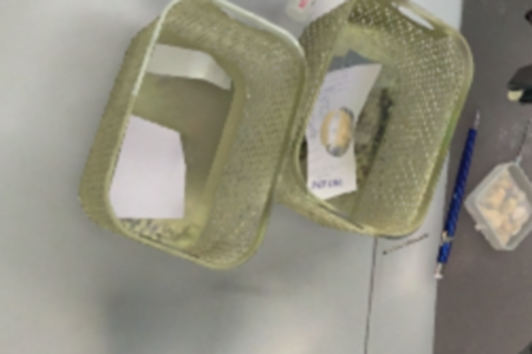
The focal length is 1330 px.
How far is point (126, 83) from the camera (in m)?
0.902
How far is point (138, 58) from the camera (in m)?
0.898
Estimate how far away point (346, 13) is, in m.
0.955
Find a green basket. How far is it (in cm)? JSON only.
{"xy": [162, 98], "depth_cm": 95.7}
